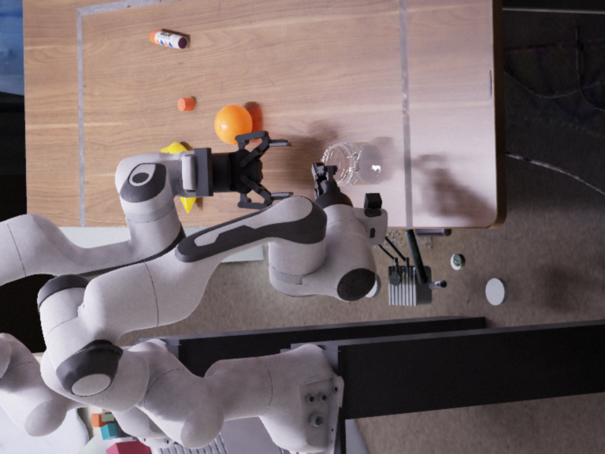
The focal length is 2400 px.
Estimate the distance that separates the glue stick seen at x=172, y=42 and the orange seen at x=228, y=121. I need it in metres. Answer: 0.28 meters.
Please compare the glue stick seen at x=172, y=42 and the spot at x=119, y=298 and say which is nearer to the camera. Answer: The spot at x=119, y=298.
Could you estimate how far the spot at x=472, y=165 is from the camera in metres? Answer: 4.21 meters.
